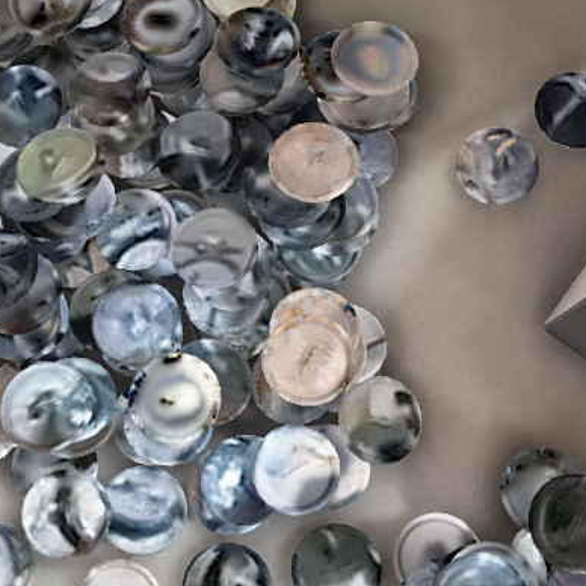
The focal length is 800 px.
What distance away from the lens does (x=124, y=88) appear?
0.638 feet

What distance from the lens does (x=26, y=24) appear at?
0.188m

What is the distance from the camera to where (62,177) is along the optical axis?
0.183m

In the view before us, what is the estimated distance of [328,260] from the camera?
0.192 metres

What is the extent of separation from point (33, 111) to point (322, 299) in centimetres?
8.4

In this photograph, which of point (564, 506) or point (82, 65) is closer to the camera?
point (564, 506)

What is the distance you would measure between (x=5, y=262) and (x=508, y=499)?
12.6cm

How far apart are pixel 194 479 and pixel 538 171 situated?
11.2 centimetres

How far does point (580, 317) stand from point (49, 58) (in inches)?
5.55

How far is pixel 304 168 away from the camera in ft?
0.602

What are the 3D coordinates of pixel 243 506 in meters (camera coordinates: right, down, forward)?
(-0.011, 0.049, 0.178)

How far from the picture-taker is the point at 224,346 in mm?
182

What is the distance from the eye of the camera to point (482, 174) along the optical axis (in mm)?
201

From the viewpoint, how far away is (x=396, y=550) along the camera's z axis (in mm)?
177

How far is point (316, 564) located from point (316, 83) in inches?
4.38

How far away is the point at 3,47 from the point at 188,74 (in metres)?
0.045

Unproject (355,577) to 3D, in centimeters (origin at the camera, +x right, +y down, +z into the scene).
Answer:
(1.4, 6.5, 17.7)

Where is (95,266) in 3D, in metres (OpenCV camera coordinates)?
(-0.048, -0.006, 0.195)

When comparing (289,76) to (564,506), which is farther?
(289,76)

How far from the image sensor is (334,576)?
177 millimetres
